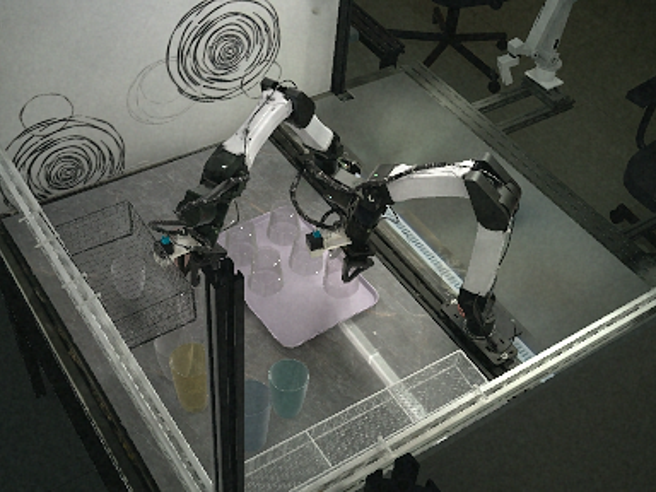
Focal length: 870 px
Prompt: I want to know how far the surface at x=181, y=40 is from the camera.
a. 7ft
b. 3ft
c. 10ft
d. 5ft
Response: a

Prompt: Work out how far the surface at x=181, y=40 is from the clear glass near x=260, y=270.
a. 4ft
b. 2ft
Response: b

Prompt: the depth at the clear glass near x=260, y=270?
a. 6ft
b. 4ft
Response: a

